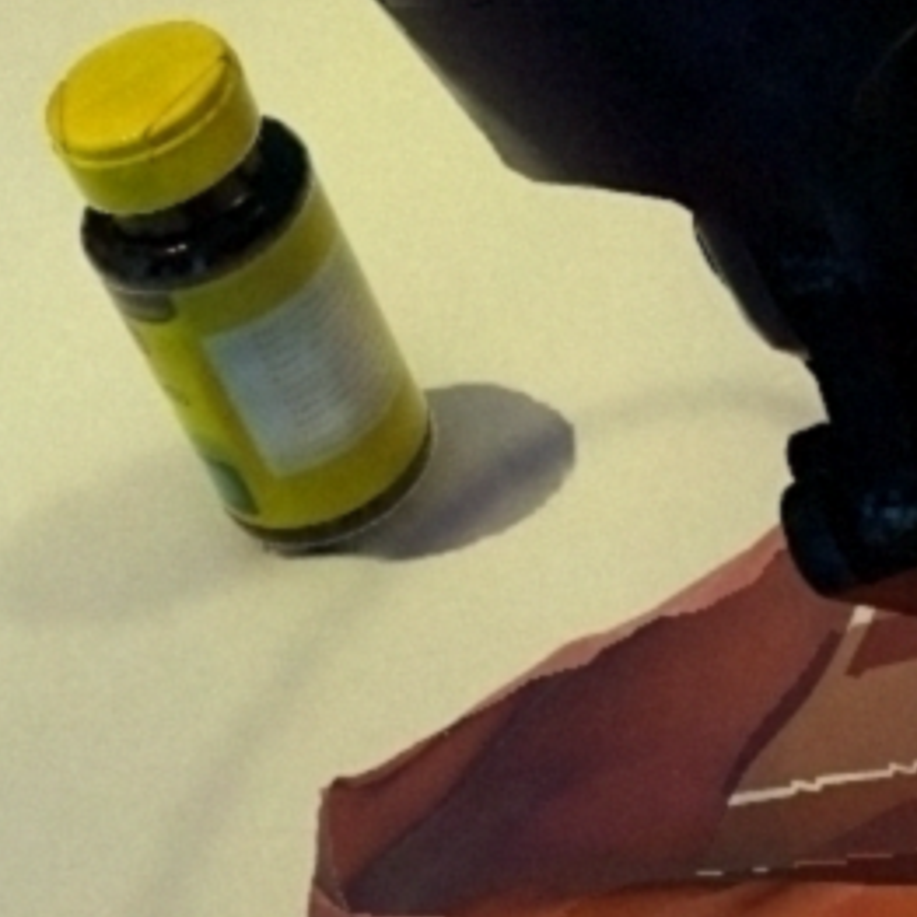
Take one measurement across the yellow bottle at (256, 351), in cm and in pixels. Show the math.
Real size ≈ 4.8 cm
Edges: (164, 399), (373, 292)
Apparent size = √((373 - 164)² + (399 - 292)²) = 235 px
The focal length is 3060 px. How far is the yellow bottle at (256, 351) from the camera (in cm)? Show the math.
Distance = focal length × real size / apparent size = 3060 × 4.8 / 235 = 62.5 cm
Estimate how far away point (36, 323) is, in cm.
74.7
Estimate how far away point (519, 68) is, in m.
0.342
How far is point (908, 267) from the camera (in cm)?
34.9
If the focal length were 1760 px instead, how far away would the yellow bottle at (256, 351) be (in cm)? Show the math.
Distance = focal length × real size / apparent size = 1760 × 4.8 / 235 = 35.9 cm
